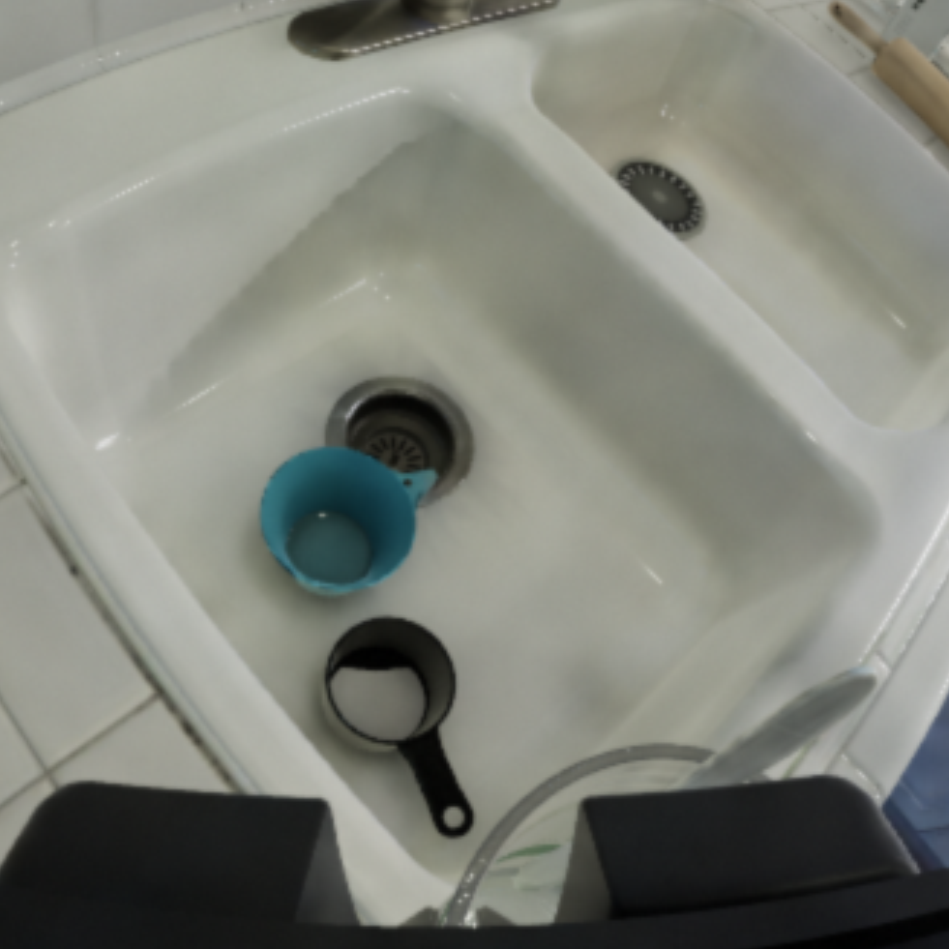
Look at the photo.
Q: How wide is the teal cup at (323, 529) from the gripper's point of view?
[A] 10 centimetres
[B] 20 centimetres
[C] 40 centimetres
A: [A]
Q: How far off is the teal cup at (323, 529) from whoever took this picture?
[A] 96 centimetres
[B] 303 centimetres
[C] 171 centimetres
[D] 54 centimetres
A: [D]
